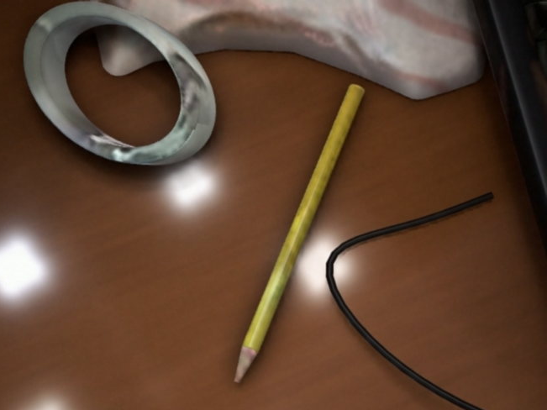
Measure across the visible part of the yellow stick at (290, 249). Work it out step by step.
Real span ≈ 15.0 cm
Endpoints: (236, 383), (357, 85)
Span in pixels = sqrt((357 - 236)^2 + (383 - 85)^2) = 322 px
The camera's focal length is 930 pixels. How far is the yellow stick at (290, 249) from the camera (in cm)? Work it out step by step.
Depth = focal length * real span / span in pixels = 930 * 15.0 / 322 = 43.3 cm
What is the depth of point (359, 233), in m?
0.42
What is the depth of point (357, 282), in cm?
40.9
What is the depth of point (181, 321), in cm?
40.4
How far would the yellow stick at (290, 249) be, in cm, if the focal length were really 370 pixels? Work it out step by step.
Depth = focal length * real span / span in pixels = 370 * 15.0 / 322 = 17.2 cm
